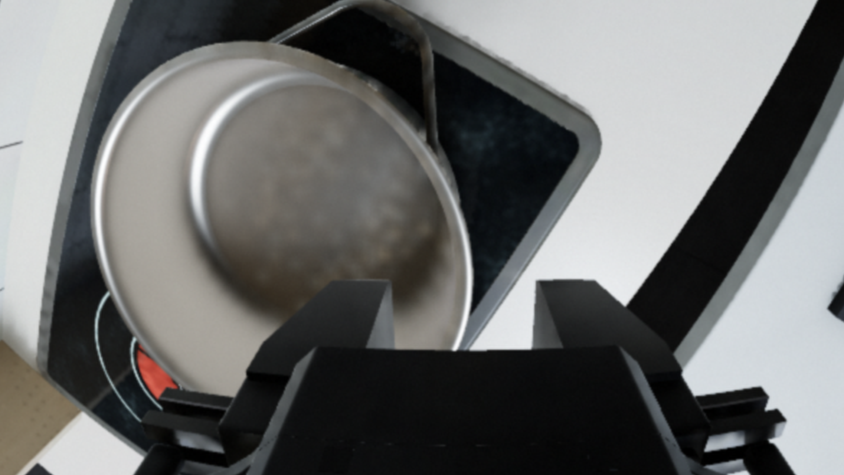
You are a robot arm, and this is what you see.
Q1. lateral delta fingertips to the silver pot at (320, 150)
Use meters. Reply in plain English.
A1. Best guess: 0.050 m to the left.

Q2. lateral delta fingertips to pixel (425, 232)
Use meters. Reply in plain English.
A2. Best guess: 0.013 m to the left.

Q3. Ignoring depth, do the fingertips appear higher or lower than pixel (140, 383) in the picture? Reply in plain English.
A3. In the picture, the fingertips appear higher than pixel (140, 383).

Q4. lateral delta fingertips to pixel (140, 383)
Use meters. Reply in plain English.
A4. Best guess: 0.162 m to the left.

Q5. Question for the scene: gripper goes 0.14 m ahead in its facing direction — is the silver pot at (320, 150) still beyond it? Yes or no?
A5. no

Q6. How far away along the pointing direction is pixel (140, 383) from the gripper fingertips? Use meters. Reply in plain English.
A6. 0.086 m ahead.

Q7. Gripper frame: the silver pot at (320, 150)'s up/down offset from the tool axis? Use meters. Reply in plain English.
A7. Around 0.020 m up, I think.

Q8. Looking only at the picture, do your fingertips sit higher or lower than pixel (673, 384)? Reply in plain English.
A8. The fingertips are higher in the picture.

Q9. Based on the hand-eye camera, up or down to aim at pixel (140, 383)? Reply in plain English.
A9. Shift down, then it points at pixel (140, 383).

